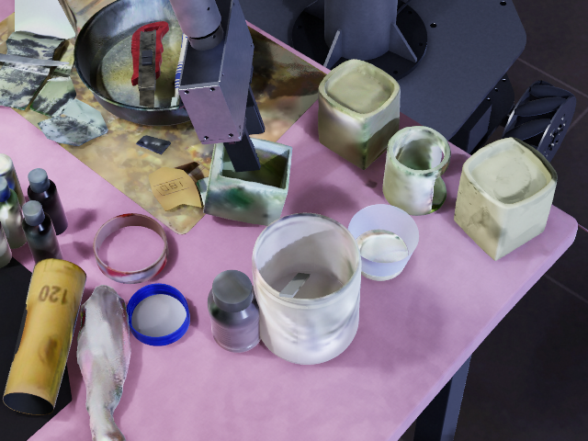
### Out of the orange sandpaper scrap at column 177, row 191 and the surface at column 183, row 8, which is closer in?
The surface at column 183, row 8.

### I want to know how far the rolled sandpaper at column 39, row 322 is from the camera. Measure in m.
1.2 m.

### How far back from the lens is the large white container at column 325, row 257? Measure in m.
1.2 m.

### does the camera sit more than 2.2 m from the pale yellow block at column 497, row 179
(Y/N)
N.

